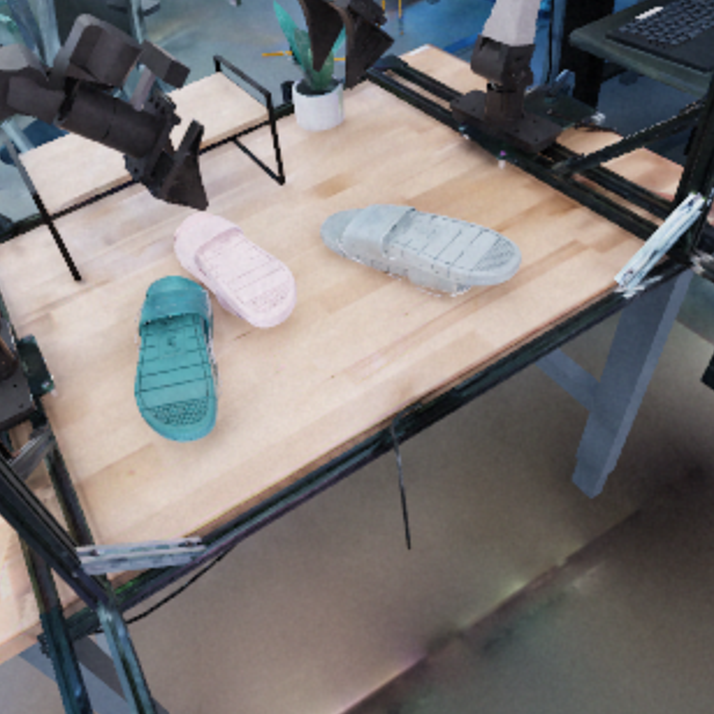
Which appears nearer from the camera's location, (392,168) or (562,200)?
(562,200)

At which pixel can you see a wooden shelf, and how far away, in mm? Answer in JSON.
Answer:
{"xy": [61, 184], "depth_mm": 960}

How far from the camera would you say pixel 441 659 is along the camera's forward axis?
1.463 m

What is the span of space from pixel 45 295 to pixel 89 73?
48.5 cm

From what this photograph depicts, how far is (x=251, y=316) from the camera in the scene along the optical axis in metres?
0.871

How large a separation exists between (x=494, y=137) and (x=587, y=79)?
0.487m

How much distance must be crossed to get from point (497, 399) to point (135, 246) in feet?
3.732

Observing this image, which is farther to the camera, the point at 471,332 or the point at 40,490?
the point at 471,332

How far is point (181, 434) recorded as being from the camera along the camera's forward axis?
30.42 inches

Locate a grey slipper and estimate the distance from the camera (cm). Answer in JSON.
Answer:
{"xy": [358, 230], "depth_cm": 97.8}

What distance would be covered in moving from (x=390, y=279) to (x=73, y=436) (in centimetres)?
50.1

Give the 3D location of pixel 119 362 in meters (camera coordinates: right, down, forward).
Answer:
(-0.348, 0.007, 0.912)

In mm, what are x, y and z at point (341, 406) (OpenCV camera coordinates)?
(-26, 60, 845)

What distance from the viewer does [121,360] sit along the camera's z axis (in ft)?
3.001

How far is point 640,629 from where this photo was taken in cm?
149.6

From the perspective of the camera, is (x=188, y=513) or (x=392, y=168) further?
(x=392, y=168)

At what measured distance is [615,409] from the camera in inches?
55.94

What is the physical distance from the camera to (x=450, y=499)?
1695 mm

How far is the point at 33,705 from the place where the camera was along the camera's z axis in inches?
55.56
